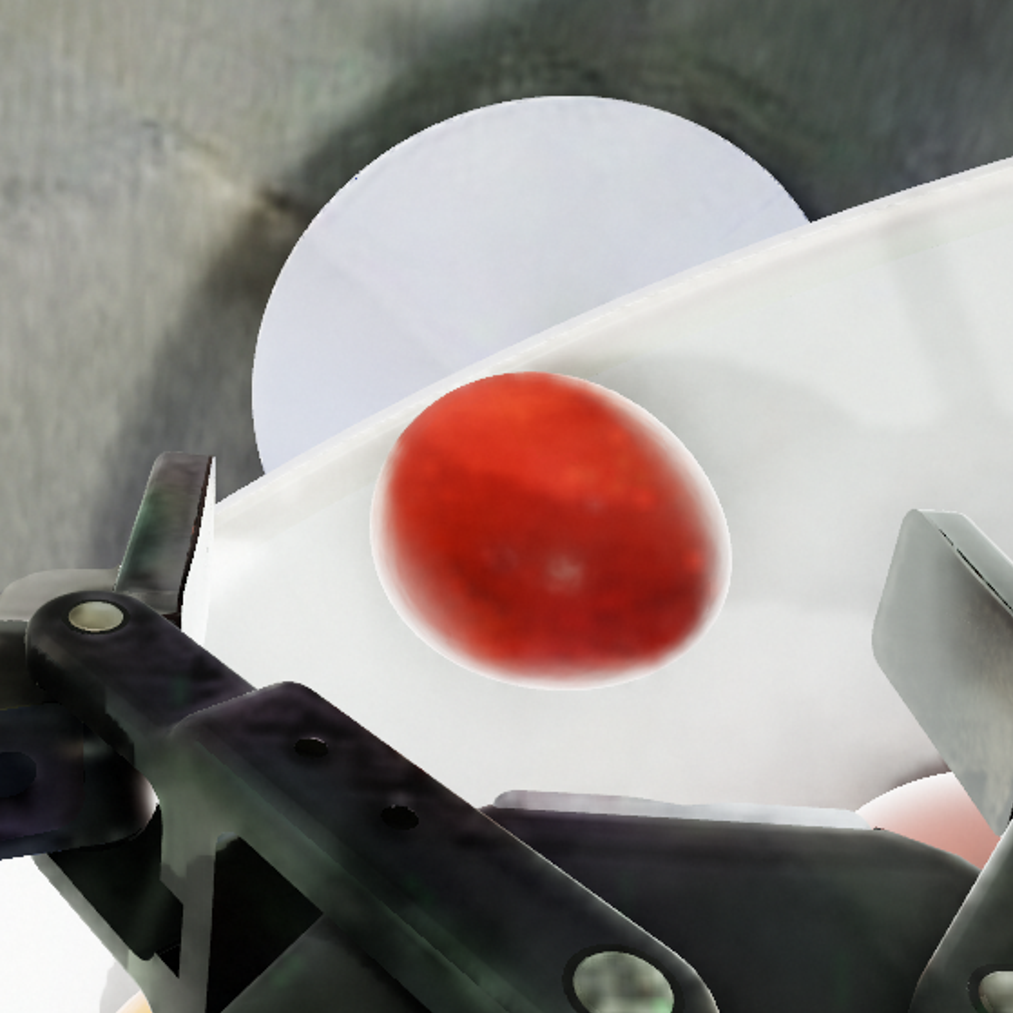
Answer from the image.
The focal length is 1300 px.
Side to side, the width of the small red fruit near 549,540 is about 4.6 cm.
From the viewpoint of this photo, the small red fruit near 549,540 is 15.5 cm away.
